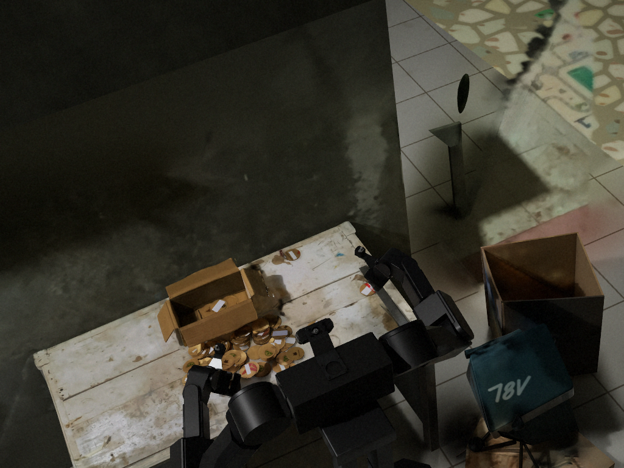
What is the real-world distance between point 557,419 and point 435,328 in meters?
0.939

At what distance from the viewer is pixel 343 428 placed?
2.188 m

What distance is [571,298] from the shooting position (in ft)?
10.091

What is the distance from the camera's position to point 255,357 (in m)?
2.827

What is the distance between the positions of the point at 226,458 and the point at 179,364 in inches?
26.50

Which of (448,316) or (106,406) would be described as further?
(106,406)

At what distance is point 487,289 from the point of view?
3468mm

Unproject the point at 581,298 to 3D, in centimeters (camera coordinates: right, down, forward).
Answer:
(90.3, 21.8, 307.5)

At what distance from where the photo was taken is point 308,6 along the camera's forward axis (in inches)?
103.19

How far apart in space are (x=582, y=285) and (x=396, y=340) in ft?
4.512

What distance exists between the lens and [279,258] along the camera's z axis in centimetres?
311.8

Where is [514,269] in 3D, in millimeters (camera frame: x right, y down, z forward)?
(751, 132, 3399)

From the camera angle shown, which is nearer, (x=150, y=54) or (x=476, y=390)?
(x=150, y=54)

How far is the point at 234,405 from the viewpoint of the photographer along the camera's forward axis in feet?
7.061

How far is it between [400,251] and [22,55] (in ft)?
3.921

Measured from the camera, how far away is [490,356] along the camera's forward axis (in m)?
2.999

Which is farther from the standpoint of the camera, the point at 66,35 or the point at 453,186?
the point at 453,186
